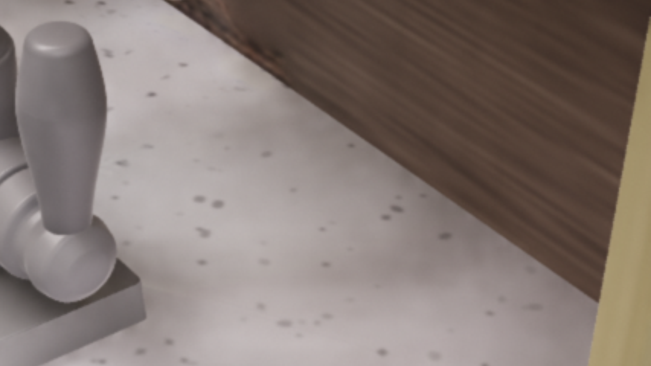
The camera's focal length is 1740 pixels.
the tap lever width, estimated ... 0.8 inches
the tap lever distance from lens ... 16.1 inches
